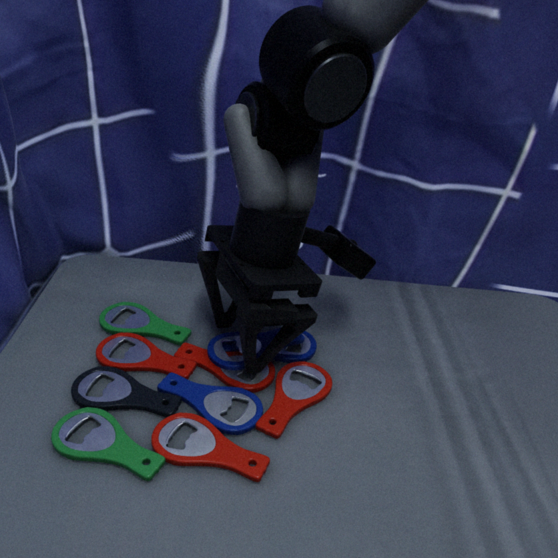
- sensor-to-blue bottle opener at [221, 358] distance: 49 cm.
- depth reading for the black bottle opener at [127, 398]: 44 cm.
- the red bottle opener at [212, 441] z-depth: 41 cm.
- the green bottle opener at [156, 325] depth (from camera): 53 cm.
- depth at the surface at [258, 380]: 48 cm.
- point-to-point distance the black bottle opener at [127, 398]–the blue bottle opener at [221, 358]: 9 cm.
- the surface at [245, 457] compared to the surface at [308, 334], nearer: The surface at [245, 457].
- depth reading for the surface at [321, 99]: 37 cm.
